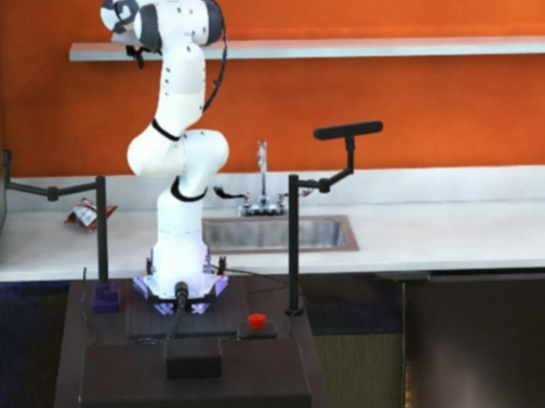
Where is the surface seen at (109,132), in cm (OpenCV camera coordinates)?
(-47.9, -21.2, 561.4)

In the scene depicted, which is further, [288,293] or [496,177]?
[496,177]

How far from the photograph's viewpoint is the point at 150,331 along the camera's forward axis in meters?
4.58

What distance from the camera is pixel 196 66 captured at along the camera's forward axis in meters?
4.60

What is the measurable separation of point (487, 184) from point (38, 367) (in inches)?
58.45

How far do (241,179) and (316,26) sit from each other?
1.664 feet

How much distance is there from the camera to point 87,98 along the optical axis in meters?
5.58

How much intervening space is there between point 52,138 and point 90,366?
1.60m

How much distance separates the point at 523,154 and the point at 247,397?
6.638 ft

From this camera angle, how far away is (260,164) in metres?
5.46

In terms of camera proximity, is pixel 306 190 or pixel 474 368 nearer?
pixel 474 368

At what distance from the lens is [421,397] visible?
5.17m

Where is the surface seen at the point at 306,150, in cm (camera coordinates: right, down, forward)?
(10.1, -15.9, 566.5)

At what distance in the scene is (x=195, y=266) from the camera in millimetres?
4730

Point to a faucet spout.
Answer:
(262, 141)

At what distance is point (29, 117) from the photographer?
558.8 cm

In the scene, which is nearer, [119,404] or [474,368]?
[119,404]

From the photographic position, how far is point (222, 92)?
5.60 meters
